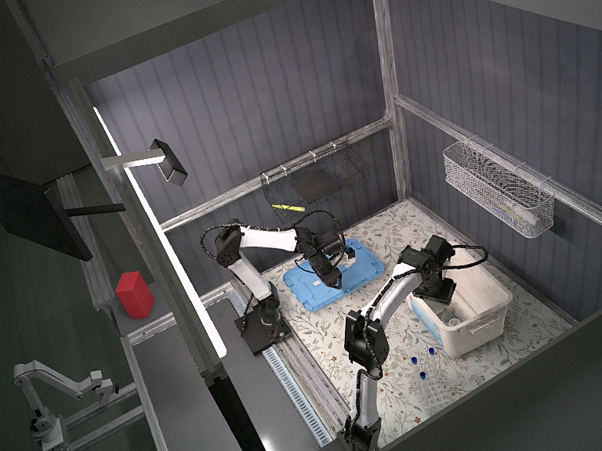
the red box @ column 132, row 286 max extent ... 19 cm
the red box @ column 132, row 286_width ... 12 cm
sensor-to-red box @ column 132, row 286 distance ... 214 cm
